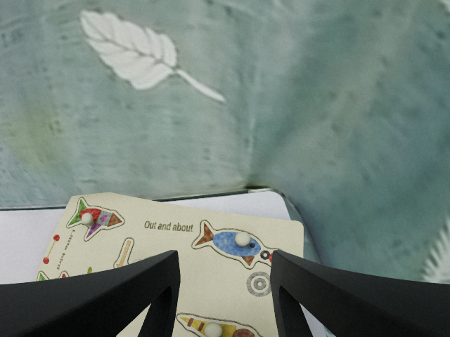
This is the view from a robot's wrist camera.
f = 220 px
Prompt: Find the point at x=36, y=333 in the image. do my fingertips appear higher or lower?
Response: Higher.

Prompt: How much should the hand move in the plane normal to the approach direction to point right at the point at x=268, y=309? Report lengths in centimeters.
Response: 2.9 centimeters right; 6.7 centimeters down.

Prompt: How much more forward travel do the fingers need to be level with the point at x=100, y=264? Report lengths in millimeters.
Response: 62 millimeters.

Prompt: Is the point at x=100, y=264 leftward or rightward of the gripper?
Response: Left.

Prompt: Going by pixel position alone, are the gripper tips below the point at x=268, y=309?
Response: No.

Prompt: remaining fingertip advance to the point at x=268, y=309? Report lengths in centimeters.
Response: 4.0 centimeters.

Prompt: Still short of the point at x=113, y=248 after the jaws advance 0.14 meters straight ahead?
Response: No.

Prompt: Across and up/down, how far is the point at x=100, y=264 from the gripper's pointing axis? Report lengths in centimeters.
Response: 9.9 centimeters left; 5.1 centimeters down.

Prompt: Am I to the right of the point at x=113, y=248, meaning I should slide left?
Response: Yes.

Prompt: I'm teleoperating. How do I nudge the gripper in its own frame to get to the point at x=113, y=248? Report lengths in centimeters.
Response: 9.1 centimeters left; 4.2 centimeters down; 7.4 centimeters forward.

